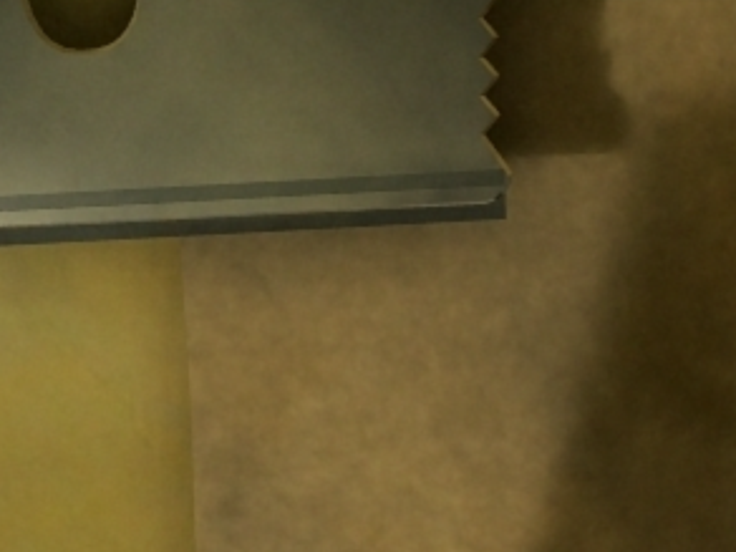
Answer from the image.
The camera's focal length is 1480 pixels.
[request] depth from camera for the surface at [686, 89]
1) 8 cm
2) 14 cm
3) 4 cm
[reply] 2
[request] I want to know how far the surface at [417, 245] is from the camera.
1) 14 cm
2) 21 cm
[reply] 1
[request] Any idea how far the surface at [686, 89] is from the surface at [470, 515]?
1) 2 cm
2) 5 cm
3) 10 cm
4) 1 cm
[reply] 2
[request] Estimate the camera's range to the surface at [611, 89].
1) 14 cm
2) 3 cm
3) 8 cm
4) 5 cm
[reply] 1
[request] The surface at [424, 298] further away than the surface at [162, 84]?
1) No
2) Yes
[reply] 2
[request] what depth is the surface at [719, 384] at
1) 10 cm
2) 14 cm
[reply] 2
